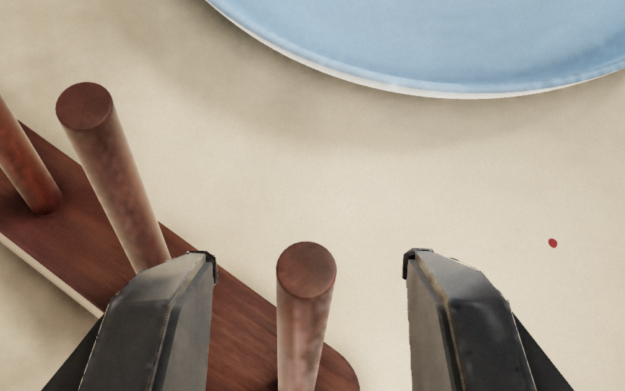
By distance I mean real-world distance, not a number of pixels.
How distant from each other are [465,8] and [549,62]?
0.030m

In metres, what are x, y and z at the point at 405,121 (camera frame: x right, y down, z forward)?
(0.026, -0.021, 0.224)

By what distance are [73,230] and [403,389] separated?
88mm

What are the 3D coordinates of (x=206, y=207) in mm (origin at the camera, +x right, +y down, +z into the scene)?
(-28, 3, 211)

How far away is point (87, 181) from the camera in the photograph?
19.3cm

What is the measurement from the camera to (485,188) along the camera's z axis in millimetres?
216

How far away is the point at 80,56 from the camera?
230mm

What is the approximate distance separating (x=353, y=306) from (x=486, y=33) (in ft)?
0.298

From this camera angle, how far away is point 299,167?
21.7cm

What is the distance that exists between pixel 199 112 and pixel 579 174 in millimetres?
107

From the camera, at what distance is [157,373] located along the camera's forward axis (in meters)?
0.075

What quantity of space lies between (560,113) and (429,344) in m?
0.156

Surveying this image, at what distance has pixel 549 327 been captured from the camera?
20.0 centimetres

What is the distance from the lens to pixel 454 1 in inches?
9.29

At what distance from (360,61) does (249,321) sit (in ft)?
0.274

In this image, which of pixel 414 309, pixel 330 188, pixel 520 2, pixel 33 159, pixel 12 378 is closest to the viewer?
pixel 414 309

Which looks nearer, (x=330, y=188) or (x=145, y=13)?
(x=330, y=188)

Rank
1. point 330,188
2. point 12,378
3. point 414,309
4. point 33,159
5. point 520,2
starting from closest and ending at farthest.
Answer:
1. point 414,309
2. point 33,159
3. point 12,378
4. point 330,188
5. point 520,2

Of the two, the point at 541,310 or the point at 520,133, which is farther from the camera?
the point at 520,133

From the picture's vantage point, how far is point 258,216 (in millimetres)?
211

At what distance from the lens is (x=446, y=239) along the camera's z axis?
0.687ft

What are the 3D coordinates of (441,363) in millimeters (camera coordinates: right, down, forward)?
(13, 17, 80)

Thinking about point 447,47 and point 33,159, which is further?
point 447,47
